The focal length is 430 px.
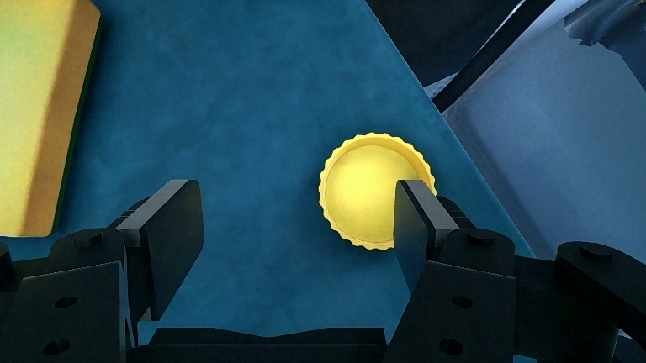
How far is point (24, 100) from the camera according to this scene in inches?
6.41

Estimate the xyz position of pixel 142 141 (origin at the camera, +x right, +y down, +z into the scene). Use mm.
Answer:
(-78, -17, 188)

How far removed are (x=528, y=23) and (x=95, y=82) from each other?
296 millimetres

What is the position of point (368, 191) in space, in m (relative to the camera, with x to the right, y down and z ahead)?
(0.019, 0.004, 0.184)

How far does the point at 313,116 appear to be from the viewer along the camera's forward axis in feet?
0.624

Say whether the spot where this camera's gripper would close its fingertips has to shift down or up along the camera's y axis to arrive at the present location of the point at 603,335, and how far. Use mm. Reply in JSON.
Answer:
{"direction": "down", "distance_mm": 17}

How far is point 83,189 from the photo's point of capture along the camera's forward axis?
18.5 cm

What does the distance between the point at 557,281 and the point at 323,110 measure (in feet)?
0.428

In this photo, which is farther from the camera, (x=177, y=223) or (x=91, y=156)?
(x=91, y=156)

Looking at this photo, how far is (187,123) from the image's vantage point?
0.189m

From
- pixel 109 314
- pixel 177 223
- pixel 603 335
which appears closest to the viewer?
pixel 109 314

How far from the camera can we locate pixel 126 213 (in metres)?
0.107

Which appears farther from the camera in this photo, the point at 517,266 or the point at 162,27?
the point at 162,27

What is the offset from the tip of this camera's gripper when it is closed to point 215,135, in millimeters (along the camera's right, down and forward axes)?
(-40, -30, 64)

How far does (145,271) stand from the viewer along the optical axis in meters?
0.091

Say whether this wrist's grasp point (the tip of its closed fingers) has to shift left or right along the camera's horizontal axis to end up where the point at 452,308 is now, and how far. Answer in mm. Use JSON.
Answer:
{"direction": "right", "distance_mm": 23}

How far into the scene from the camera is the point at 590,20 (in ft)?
1.094

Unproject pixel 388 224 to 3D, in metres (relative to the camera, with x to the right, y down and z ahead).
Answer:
(0.027, 0.018, 0.182)

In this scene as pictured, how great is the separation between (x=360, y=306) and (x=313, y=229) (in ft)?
0.122

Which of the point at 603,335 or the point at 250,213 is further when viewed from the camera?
the point at 250,213

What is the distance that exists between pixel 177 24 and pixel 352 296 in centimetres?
14.3

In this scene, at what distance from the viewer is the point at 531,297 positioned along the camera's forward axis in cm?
7.5

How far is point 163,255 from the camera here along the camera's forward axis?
0.097m

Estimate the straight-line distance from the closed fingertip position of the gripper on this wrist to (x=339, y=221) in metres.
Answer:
0.060

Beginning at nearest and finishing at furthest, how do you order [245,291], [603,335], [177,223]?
[603,335] < [177,223] < [245,291]

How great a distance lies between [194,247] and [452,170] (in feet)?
0.382
